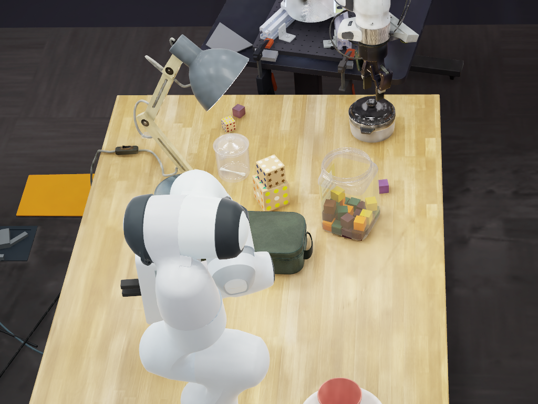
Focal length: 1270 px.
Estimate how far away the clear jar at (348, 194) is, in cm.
310.4
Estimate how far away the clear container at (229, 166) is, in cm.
329.4
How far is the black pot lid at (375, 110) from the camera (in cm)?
337.8
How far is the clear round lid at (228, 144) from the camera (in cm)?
328.1
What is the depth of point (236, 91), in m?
4.835
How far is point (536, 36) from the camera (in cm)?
498.1
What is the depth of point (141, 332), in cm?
290.8
